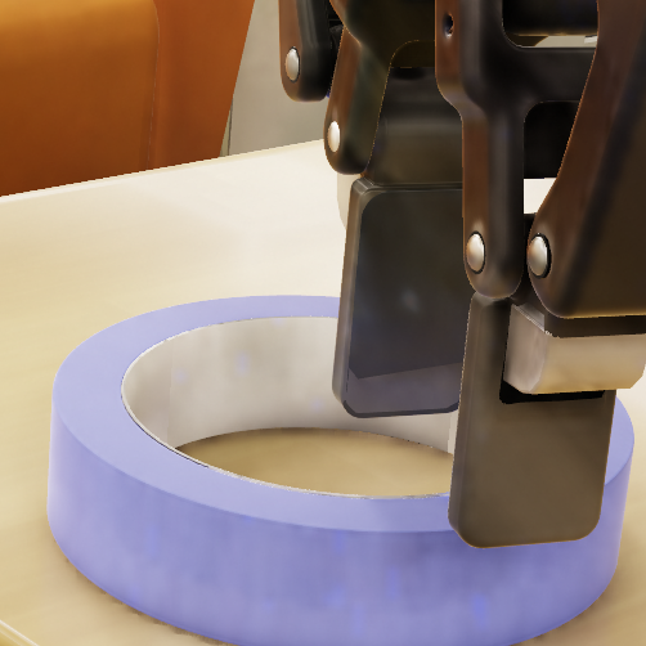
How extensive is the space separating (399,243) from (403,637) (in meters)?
0.061

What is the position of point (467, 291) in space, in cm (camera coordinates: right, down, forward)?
(2.3, -0.5, 37.1)

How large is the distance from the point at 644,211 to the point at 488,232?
0.030 metres

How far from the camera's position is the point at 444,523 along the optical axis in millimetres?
359

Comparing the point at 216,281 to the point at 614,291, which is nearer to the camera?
the point at 614,291

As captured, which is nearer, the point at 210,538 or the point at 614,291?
the point at 614,291

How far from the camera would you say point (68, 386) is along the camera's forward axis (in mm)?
397

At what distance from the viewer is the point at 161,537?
0.364m

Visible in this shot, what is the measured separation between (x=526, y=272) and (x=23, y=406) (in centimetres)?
16.1

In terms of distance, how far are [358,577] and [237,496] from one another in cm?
2.3

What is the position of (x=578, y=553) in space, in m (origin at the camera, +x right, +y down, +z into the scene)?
(0.041, 0.037, 0.376)

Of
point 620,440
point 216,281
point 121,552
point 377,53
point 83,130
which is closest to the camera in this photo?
point 377,53

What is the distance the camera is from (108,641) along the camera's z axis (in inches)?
14.28

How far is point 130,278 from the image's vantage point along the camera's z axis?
1.697 feet

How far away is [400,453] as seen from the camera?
440 mm

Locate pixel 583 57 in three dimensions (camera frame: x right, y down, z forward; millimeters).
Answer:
(34, -35, 309)

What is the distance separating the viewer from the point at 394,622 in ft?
1.181

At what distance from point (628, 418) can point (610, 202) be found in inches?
5.05

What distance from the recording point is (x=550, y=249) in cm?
29.3

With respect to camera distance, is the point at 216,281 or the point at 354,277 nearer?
the point at 354,277

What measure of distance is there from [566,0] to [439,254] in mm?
70

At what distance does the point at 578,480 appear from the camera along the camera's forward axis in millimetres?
332

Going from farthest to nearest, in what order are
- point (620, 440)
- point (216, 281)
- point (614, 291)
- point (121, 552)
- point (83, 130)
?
point (83, 130) > point (216, 281) > point (620, 440) > point (121, 552) > point (614, 291)
